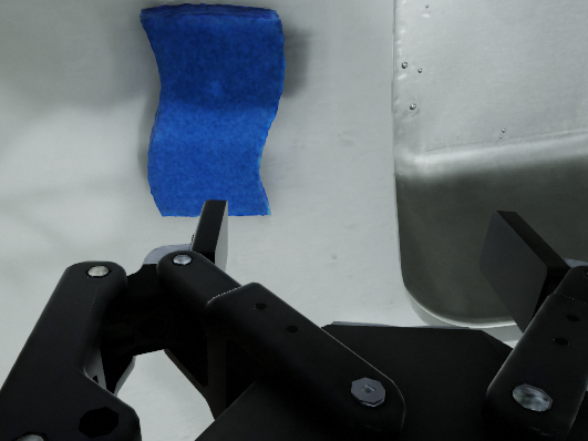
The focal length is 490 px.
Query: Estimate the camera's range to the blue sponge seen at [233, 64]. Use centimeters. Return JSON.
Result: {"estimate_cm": 25.3}
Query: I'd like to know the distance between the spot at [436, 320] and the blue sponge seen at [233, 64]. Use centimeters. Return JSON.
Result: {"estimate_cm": 25.9}
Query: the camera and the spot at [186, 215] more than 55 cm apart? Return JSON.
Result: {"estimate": false}
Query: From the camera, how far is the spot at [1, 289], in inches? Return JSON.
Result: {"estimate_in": 13.5}
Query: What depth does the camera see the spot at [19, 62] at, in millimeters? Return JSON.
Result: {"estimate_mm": 269}
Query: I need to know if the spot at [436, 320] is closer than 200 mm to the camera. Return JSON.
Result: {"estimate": false}
